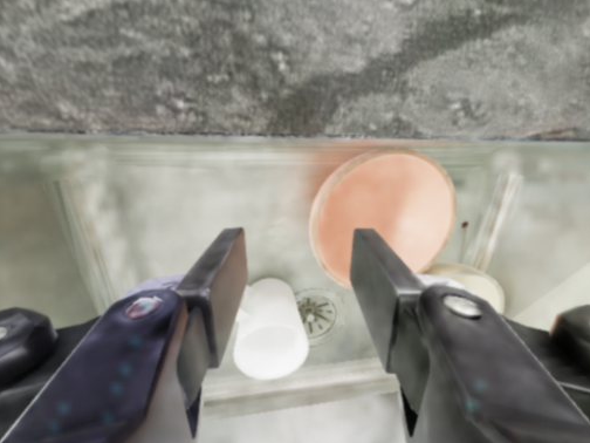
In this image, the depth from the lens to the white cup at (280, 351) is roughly 278 mm.
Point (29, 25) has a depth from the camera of 89 mm.
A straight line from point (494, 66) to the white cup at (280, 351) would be 314 mm long.
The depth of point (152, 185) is 250 mm.
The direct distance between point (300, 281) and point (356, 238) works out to 266 mm.
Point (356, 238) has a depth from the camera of 75 mm.
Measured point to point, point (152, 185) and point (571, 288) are 471 mm apart.
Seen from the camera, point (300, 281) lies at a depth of 328 mm.
